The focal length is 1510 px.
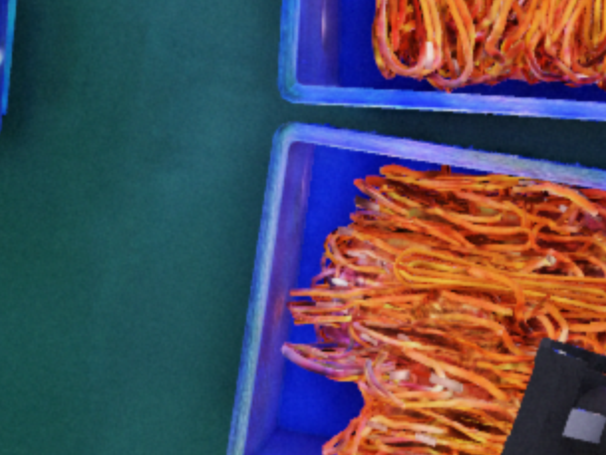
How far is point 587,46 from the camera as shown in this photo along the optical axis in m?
1.28

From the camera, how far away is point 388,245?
4.380 ft

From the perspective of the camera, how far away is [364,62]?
4.657ft

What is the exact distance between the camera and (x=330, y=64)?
139.9 centimetres

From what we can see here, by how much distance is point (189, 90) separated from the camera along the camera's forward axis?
4.778 ft

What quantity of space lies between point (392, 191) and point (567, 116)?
0.18 metres

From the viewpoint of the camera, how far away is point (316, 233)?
143.9 centimetres

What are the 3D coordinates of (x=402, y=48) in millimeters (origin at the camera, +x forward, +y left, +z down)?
(1323, -87, -157)

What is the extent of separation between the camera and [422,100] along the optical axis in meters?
1.27

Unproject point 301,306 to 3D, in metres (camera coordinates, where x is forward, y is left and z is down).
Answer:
(1.336, 0.002, 0.070)

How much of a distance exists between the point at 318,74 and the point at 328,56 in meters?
0.04

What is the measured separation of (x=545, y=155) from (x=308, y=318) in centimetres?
27.7

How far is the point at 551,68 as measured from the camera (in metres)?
1.31

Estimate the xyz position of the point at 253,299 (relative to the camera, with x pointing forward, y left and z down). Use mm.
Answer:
(1307, 43, 62)

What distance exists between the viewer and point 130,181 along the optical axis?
57.84 inches
